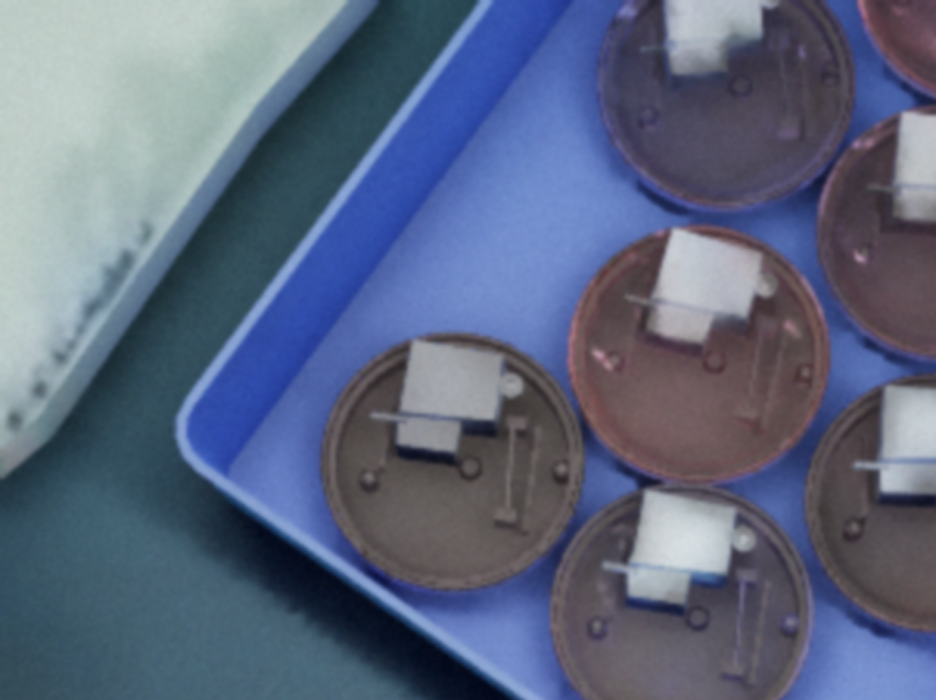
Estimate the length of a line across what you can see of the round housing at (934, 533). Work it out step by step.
True size ≈ 6.6 cm
Opposite edges: (934, 373), (934, 637)
Size in the image = 637 − 373 = 264 px
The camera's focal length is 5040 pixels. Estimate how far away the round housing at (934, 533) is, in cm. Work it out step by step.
Distance from the camera = focal length × true size / size in the image = 5040 × 6.6 / 264 = 126.0 cm
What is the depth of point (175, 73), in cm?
122.8
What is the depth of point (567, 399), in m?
1.23
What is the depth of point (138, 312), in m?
1.25
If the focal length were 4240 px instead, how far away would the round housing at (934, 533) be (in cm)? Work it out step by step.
Distance from the camera = focal length × true size / size in the image = 4240 × 6.6 / 264 = 106.0 cm
